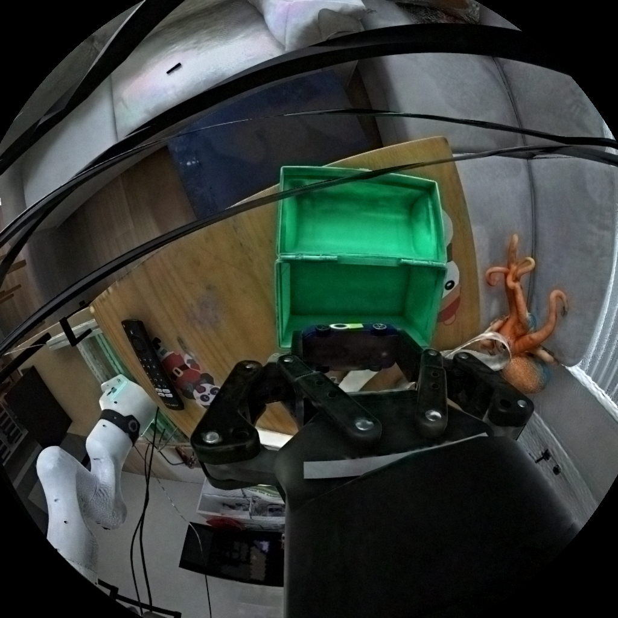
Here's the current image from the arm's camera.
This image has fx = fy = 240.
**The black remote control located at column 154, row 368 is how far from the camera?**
26.6 cm, roughly.

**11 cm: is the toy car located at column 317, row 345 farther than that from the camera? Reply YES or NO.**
YES

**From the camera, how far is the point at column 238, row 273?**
Somewhere near 23.6 cm.

